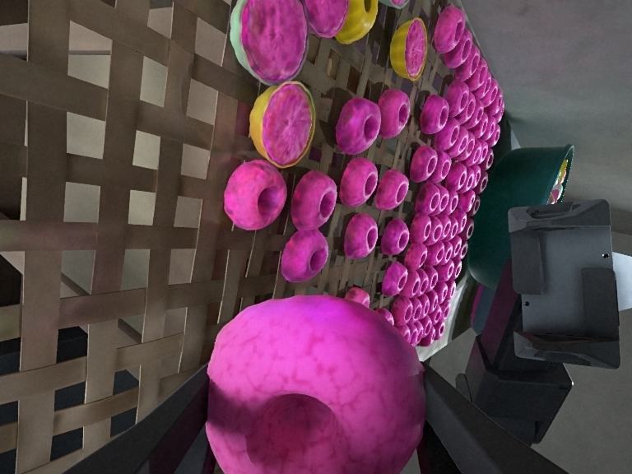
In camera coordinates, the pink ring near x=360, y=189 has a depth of 41.5 cm.
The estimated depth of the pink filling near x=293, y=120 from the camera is 29.6 cm.
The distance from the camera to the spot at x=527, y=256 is 31.5 cm.
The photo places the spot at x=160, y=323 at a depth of 28.3 cm.
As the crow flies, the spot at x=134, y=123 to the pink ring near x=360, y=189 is 24.4 cm.
